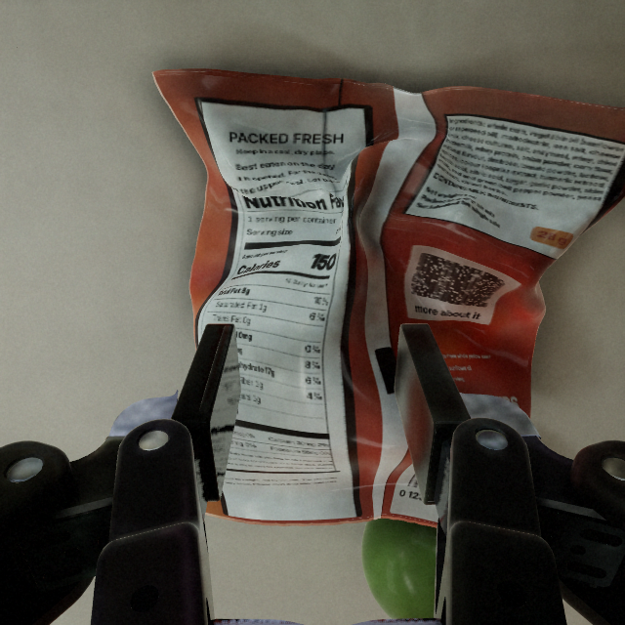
### At what distance from the camera does the spot at pixel column 321, row 276 appear? Answer in cm. Number only.
12.7

### Need depth of the spot at pixel column 58, row 228 from the camera. Answer in cm. Number only.
16.3

### Please compute the straight-line distance between the spot at pixel column 359, row 429 and the spot at pixel column 321, row 276. Answer in cm. Number only.
4.2

### Estimate, in the real 3D scene, the distance from the spot at pixel column 380, row 374 to the spot at pixel column 622, row 263. Answer in cm. Number only.
10.1

### The spot at pixel column 622, row 263 vs the spot at pixel column 359, row 429: how much deeper into the scene is the first? Answer in cm. Number only.
3.9

### How much distance separates the camera from the spot at pixel column 160, row 149? Answer in cm. Number only.
15.2

### How far is the spot at pixel column 380, row 374 from me, looking through this camera? Answer in cm. Number only.
13.4

